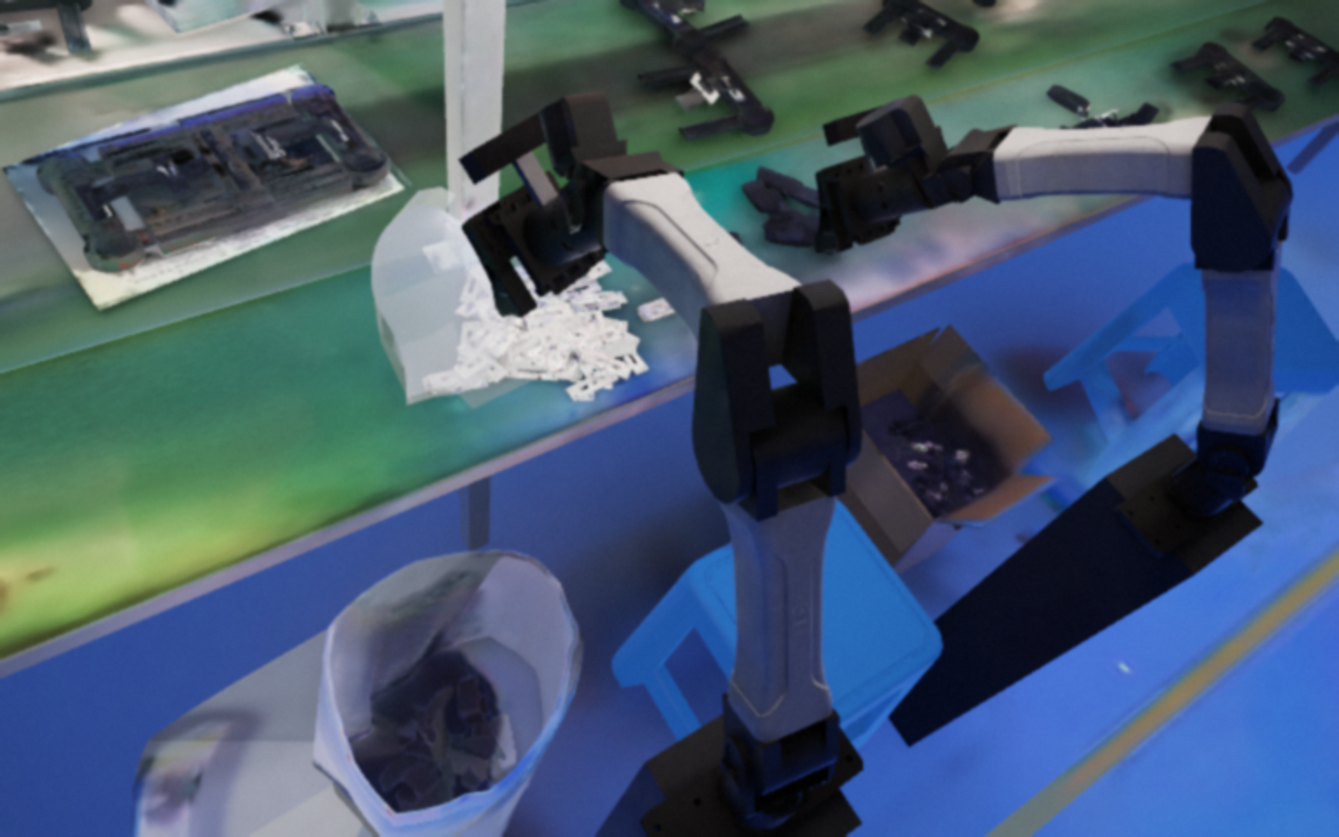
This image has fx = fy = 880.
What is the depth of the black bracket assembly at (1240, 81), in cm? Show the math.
Real size ≈ 17.0 cm
Edge pixels: (1194, 55), (1281, 104)
Size in pixels = √((1281 − 1194)² + (104 − 55)²) = 100 px
Depth = focal length × real size / size in pixels = 880 × 17.0 / 100 = 149.6 cm
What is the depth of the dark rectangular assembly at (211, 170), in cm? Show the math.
Real size ≈ 32.8 cm
Edge pixels: (71, 220), (351, 121)
Size in pixels = √((351 − 71)² + (220 − 121)²) = 297 px
Depth = focal length × real size / size in pixels = 880 × 32.8 / 297 = 97.2 cm
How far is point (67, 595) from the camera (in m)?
0.76
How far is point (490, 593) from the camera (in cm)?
115.7
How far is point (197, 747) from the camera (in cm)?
108.6
